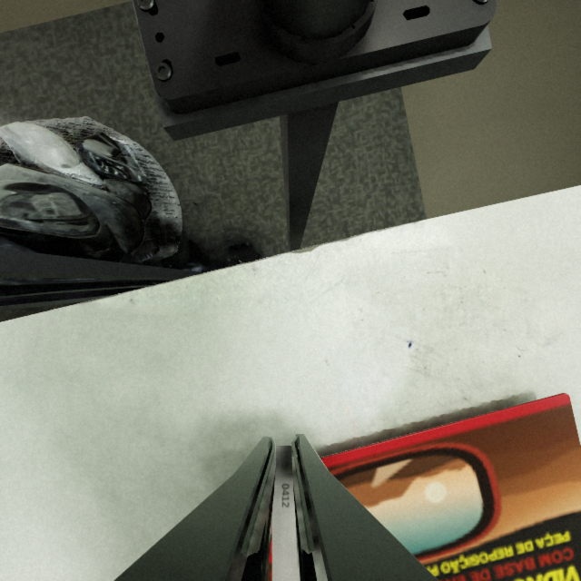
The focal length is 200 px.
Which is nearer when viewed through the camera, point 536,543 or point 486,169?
point 536,543

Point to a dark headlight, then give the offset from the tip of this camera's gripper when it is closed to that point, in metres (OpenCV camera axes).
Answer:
(94, 163), offset (-0.877, -0.643, 0.808)

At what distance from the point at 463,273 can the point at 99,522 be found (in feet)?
1.119

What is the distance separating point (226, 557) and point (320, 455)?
0.491ft

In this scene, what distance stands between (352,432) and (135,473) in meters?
0.172

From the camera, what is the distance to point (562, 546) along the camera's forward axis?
0.454 feet

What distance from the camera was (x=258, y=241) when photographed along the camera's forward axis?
1322mm

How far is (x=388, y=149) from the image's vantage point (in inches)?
51.06

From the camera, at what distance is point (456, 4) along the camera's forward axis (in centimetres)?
11.3

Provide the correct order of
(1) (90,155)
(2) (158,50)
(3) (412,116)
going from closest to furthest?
1. (2) (158,50)
2. (1) (90,155)
3. (3) (412,116)

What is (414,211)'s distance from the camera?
1313 millimetres

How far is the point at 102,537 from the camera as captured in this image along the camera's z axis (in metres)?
0.158

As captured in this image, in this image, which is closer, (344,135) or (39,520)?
(39,520)

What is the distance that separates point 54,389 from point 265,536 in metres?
0.193

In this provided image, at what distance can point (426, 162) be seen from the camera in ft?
4.268

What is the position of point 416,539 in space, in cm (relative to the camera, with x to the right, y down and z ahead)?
(8.7, 17.2, 13.8)

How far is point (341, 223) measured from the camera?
1.316 metres

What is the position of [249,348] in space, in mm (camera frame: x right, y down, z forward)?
(-31, 44, 151)
